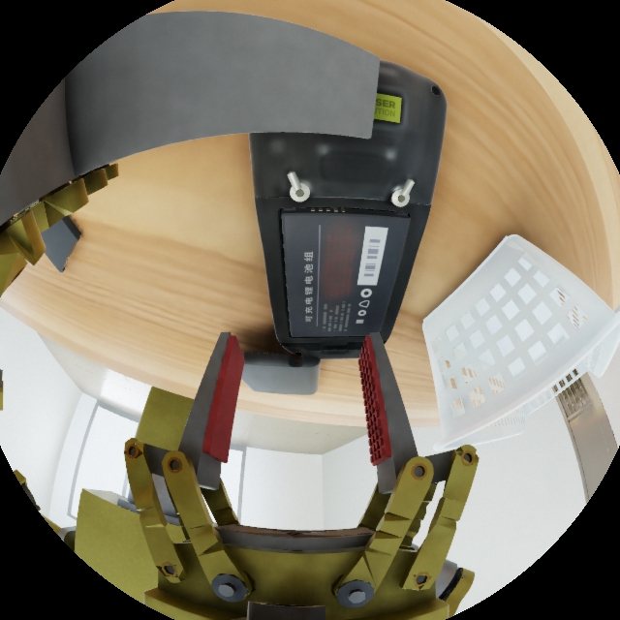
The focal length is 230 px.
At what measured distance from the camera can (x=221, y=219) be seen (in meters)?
0.10

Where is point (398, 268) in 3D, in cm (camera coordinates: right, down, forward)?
(4.1, -1.9, 10.2)

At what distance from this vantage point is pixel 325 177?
69 millimetres

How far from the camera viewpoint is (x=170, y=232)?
10.5cm

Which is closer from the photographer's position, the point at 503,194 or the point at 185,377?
the point at 503,194

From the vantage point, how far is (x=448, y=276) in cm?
12.6

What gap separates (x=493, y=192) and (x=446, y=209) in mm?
33

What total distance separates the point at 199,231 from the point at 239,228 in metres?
0.02

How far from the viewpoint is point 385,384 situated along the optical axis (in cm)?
8.6

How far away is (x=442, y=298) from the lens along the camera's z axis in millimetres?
139

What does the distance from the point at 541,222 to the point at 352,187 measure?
5.52 inches

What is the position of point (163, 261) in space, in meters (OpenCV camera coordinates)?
(-0.086, -0.029, 0.116)

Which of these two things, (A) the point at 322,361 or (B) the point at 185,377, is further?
(B) the point at 185,377

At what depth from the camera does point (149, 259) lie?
4.51 inches

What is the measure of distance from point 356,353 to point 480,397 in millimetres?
120

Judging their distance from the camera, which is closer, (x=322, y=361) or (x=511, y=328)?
(x=511, y=328)

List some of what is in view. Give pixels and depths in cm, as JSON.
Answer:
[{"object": "white plastic basket", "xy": [507, 328], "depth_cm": 8.7}, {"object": "black battery cover", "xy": [266, 368], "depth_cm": 14.2}]

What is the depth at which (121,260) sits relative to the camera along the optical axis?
11.3 cm
